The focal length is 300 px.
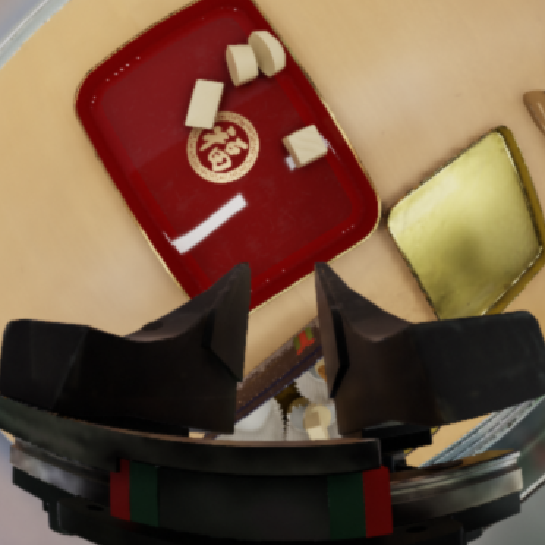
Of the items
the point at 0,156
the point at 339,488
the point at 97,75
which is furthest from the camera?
the point at 0,156

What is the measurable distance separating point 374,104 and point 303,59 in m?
0.070

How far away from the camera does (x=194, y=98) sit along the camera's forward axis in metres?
0.193

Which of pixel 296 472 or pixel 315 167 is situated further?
pixel 315 167

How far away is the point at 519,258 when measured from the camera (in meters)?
0.261

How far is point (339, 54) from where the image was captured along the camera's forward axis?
202mm

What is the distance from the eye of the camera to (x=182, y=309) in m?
0.093

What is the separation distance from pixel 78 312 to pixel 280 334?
0.640 feet

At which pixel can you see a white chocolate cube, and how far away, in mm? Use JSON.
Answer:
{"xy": [315, 148], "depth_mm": 206}

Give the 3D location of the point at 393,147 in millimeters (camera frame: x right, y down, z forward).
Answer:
(100, -106, 226)

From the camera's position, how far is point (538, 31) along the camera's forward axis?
0.183m

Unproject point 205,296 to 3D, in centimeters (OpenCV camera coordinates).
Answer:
(-2.3, 0.8, 10.4)

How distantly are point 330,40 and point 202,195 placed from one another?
0.169m

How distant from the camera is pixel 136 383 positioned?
50mm

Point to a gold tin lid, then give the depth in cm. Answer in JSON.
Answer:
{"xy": [472, 254], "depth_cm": 25.5}

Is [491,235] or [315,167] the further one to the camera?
[491,235]

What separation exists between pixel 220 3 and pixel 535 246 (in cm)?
41.1

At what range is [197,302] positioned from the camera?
99 millimetres

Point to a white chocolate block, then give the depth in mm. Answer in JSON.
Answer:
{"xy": [199, 100], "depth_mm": 194}

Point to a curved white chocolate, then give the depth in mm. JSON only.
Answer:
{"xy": [267, 54], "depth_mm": 182}

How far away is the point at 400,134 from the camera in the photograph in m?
0.223
